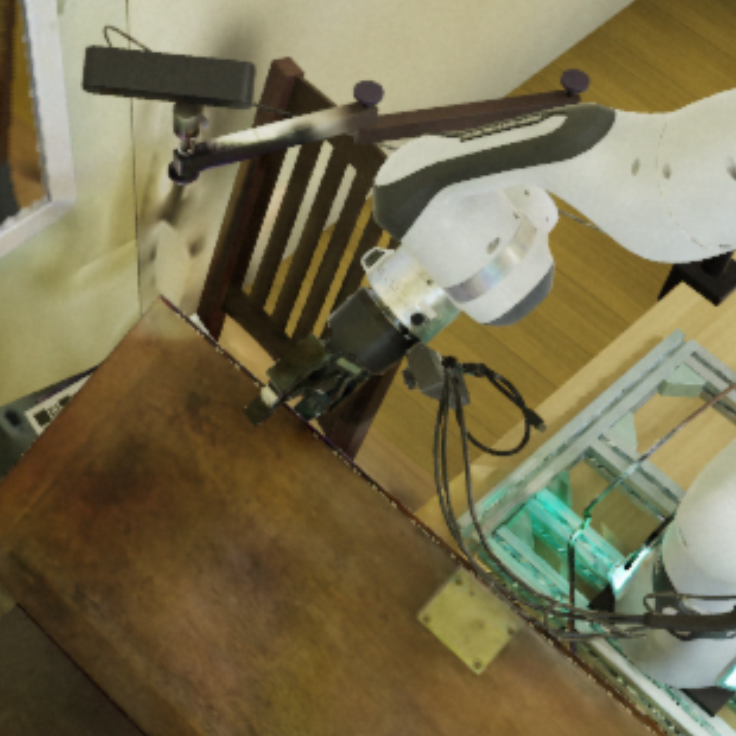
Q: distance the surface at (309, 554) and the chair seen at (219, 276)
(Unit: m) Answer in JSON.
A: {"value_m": 0.68}
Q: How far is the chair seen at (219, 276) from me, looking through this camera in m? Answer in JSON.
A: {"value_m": 1.90}
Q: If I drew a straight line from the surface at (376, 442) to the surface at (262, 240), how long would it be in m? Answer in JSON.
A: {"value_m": 0.44}
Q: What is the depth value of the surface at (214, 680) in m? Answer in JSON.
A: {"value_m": 1.30}
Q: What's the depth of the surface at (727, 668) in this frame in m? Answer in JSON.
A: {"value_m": 1.39}
